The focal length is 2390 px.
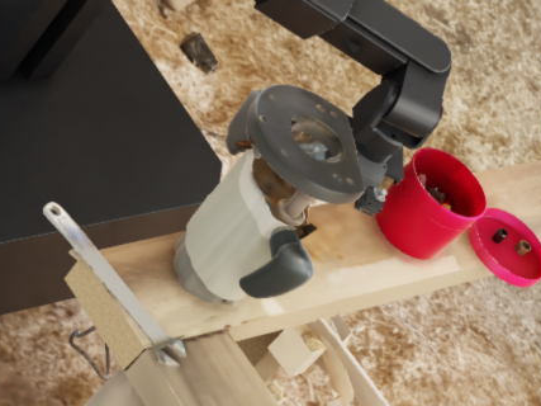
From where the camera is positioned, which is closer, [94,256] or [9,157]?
[94,256]

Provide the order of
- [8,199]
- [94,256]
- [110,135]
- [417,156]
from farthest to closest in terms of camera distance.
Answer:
1. [110,135]
2. [8,199]
3. [417,156]
4. [94,256]

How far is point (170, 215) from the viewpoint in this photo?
3.556m

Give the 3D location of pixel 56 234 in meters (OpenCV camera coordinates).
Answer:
(-0.302, 0.044, 3.364)

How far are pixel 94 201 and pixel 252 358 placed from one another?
583mm

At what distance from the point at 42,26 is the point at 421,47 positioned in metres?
0.804

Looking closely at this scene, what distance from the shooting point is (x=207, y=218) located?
2.693 meters

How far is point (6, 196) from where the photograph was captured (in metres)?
3.347

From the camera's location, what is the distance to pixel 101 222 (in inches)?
135.01

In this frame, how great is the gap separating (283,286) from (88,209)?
34.96 inches

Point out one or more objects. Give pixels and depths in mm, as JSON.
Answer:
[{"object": "cream electric router", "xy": [245, 256], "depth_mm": 2645}, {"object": "metal spanner", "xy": [123, 293], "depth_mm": 2654}]

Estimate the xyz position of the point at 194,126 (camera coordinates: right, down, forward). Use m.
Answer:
(-0.118, -0.119, 3.702)

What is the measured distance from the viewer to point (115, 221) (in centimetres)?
345.2

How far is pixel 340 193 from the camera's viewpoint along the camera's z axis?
8.445ft

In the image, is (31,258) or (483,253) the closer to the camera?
(483,253)

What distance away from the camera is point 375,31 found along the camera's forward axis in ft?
9.082

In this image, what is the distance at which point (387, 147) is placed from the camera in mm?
2822

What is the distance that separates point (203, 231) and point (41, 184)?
759 millimetres
